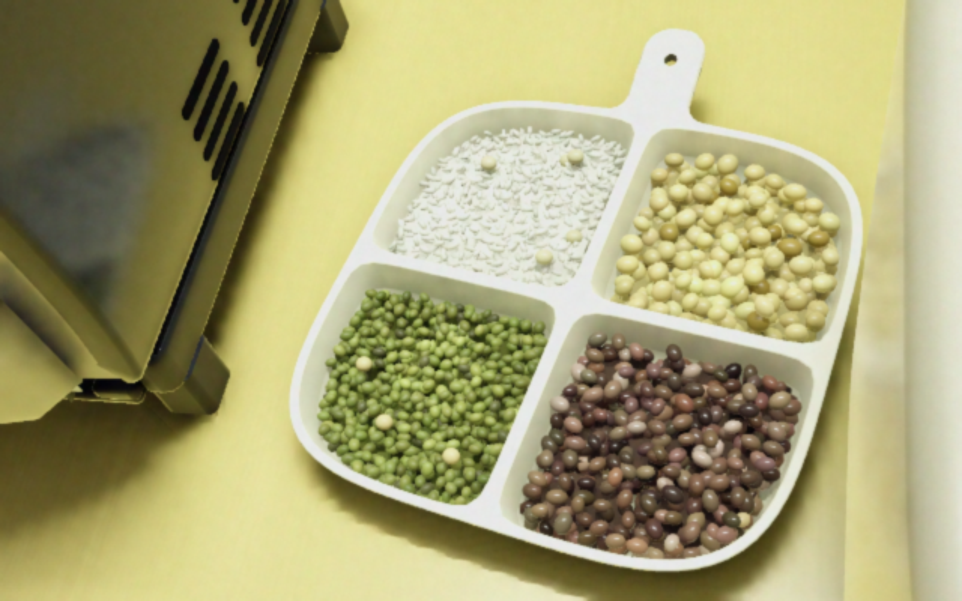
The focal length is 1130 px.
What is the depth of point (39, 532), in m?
0.378
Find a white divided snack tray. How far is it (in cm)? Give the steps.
Position in the image: (645, 135)
Opposite edges: (374, 209), (834, 362)
Size in pixels = √((834 - 374)² + (362 - 209)²) = 485 px
Real size ≈ 16.6 cm
Depth = focal length × real size / size in pixels = 1130 × 16.6 / 485 = 38.7 cm
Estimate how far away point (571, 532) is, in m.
0.327
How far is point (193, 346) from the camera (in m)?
0.375
